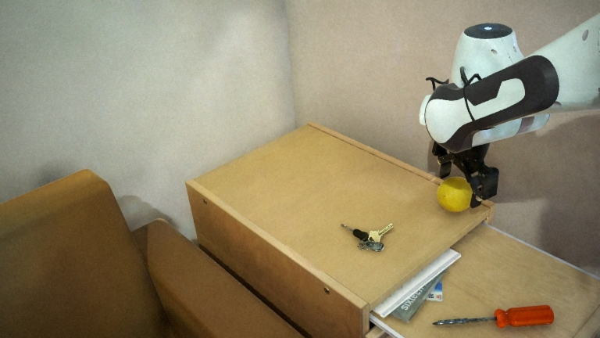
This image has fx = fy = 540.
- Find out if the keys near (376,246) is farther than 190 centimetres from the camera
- Nope.
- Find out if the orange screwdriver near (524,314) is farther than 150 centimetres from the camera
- Nope.
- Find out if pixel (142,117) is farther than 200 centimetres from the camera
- Nope.
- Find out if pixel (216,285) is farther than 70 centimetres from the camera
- Yep.
